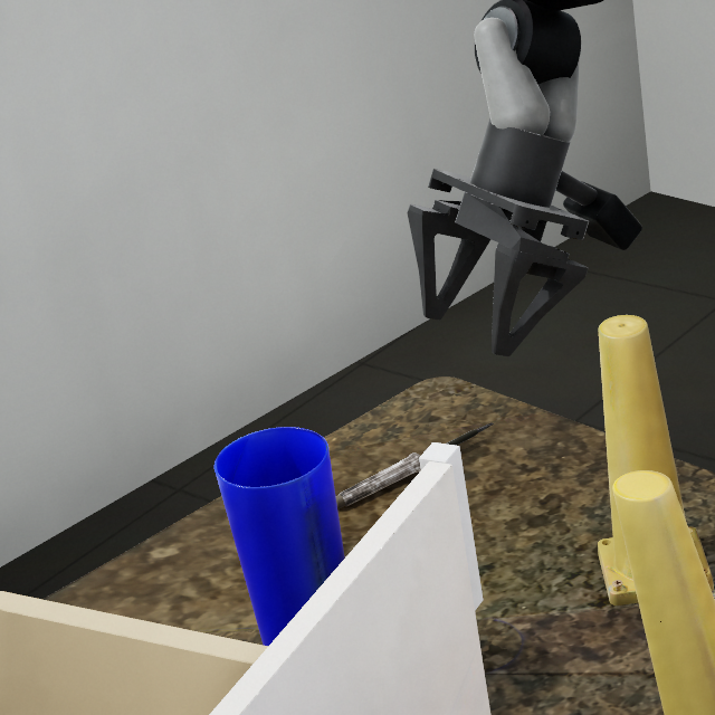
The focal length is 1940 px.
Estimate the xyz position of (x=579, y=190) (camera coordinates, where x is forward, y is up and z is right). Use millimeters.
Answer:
(1329, 115, 152)

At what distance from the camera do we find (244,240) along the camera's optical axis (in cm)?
319.1

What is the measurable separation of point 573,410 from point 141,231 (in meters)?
0.76

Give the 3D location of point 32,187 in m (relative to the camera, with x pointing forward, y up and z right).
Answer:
(2.886, 0.254, -0.483)

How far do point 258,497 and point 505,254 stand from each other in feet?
0.94

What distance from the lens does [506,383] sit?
3283mm

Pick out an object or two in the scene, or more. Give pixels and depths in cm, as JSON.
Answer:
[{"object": "screwdriver", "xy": [382, 478], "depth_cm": 131.9}]

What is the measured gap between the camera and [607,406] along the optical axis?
115.9cm

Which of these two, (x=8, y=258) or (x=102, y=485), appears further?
(x=102, y=485)

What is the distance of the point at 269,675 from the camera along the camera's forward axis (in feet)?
2.47

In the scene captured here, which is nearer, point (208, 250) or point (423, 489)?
point (423, 489)

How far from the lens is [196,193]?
10.165 feet

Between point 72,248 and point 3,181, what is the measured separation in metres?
0.17

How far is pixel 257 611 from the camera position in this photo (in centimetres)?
110.3

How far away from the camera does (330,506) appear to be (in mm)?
1075

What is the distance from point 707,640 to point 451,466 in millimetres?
198

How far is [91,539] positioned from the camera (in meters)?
3.05
